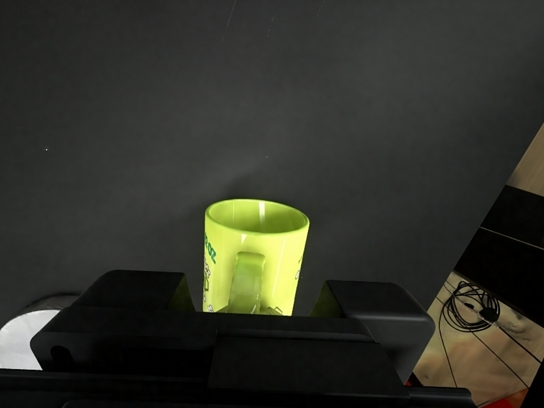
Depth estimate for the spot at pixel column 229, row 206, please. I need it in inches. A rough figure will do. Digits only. 8
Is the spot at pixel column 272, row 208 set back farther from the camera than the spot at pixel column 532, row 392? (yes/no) no
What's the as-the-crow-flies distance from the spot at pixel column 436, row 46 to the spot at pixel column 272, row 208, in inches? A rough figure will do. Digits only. 8
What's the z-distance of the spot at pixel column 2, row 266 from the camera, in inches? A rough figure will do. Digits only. 7
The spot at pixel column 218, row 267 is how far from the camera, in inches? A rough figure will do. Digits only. 6
